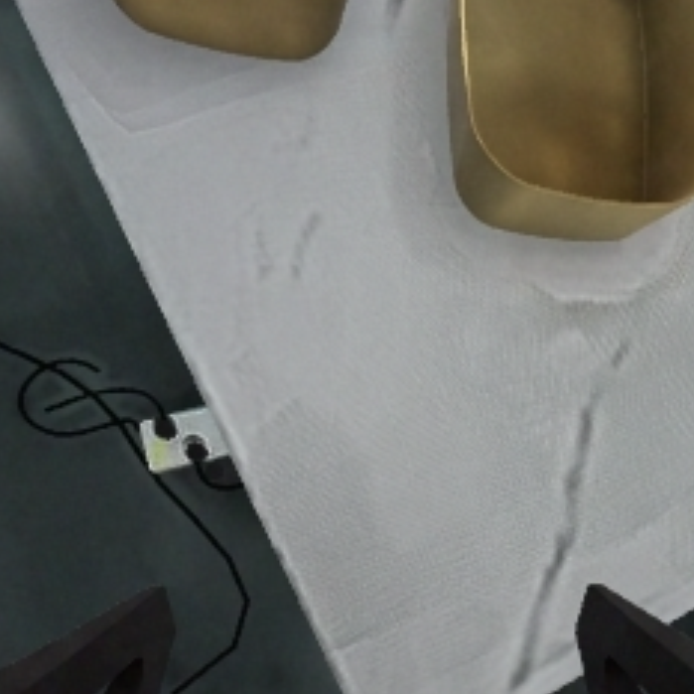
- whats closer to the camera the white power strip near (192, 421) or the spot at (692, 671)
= spot at (692, 671)
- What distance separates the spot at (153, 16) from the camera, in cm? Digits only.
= 27.0
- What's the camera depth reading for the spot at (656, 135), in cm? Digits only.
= 28.7
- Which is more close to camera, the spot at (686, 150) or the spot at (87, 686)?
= spot at (87, 686)
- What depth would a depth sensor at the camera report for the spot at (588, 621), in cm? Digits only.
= 9.1
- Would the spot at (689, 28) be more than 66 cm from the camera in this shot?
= No.
